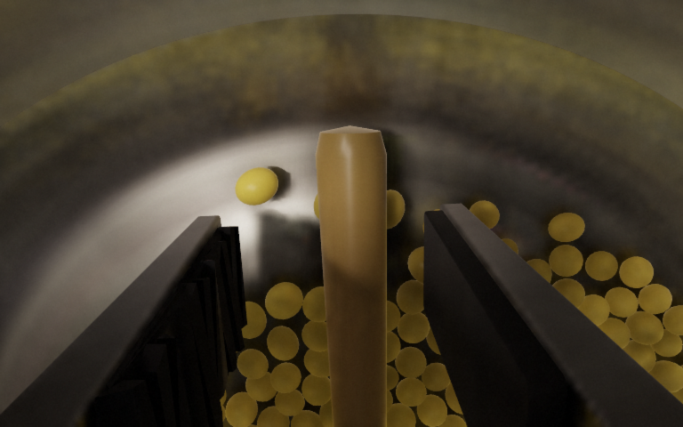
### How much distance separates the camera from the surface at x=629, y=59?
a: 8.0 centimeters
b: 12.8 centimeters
a

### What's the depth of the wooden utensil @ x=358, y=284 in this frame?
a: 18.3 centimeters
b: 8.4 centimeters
b

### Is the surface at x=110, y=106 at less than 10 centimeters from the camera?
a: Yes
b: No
a

